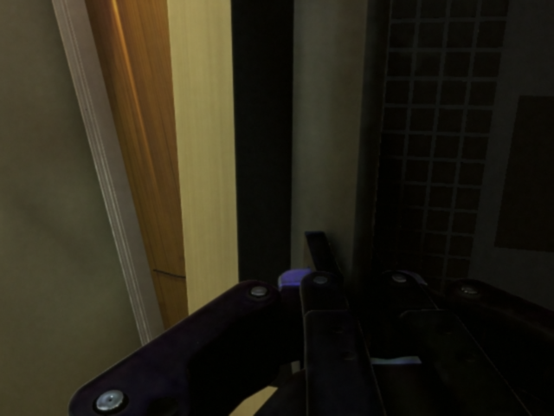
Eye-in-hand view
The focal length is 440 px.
Operator: The surface at column 499, row 363 from the surface at column 289, row 20, distance? Use a full sentence.
Robot: The surface at column 289, row 20 lies at a distance from the surface at column 499, row 363 of about 28.5 centimetres.
Operator: I want the depth gap: how far behind the surface at column 277, row 414 is the surface at column 499, row 363? Use a full sentence.
Robot: The surface at column 499, row 363 is farther from the camera than the surface at column 277, row 414 by 4.1 centimetres.
Operator: depth of the surface at column 289, row 20
Use a full sentence.
Robot: The surface at column 289, row 20 sits 33.2 centimetres from the camera.
